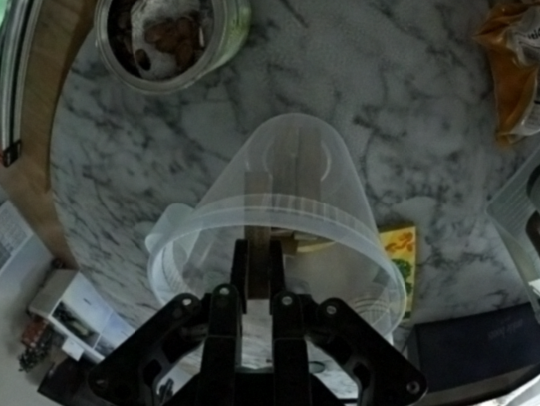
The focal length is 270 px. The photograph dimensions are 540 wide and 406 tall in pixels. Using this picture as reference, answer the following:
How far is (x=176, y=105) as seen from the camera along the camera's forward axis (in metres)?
0.206

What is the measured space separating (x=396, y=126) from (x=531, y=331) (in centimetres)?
42.9

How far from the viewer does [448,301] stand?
0.314m

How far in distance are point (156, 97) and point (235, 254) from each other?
0.153 meters

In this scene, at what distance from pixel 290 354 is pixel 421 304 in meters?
0.328

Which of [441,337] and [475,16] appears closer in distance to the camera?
[475,16]

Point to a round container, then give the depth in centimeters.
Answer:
(233,38), 13.8 centimeters

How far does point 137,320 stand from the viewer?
1.688ft

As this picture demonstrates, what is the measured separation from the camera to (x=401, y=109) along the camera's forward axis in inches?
7.08

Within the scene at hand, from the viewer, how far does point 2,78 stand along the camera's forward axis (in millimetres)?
187

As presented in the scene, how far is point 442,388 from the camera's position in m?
0.259

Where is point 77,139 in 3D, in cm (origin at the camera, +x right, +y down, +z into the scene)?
(-21.1, -7.0, 24.0)

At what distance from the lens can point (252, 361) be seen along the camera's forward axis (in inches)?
21.19

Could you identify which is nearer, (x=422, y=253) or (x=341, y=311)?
(x=341, y=311)

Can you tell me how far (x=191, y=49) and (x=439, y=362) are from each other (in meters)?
0.457

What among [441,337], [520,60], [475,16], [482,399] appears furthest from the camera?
[482,399]

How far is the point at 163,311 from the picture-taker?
0.334ft

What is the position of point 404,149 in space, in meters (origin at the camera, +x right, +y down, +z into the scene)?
(0.108, -0.043, 0.199)
